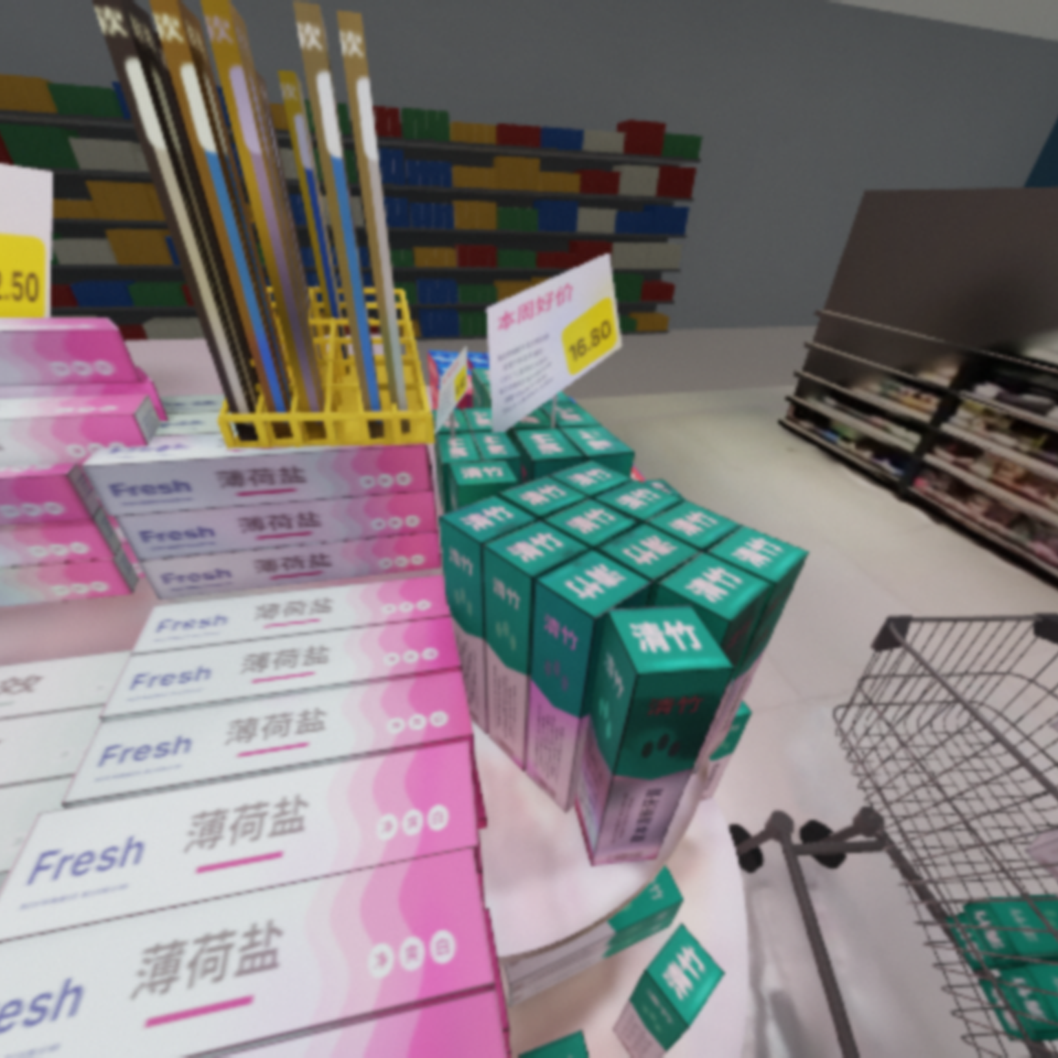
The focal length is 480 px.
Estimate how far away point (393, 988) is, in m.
0.20
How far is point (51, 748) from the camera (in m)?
0.33
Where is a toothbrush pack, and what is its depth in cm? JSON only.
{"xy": [267, 192], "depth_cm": 27.4}
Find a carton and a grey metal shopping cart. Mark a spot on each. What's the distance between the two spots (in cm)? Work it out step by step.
Carton: at (640, 781), depth ≈ 29.4 cm
Grey metal shopping cart: at (743, 840), depth ≈ 112.6 cm
Gap across the image ≈ 72.6 cm
Depth gap = 112.6 − 29.4 = 83.2 cm
Distance = √(gap across the image² + depth gap²) = √(72.6² + 83.2²) = 110.4 cm
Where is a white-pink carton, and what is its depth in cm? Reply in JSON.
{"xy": [353, 598], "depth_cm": 39.6}
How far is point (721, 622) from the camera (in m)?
0.27
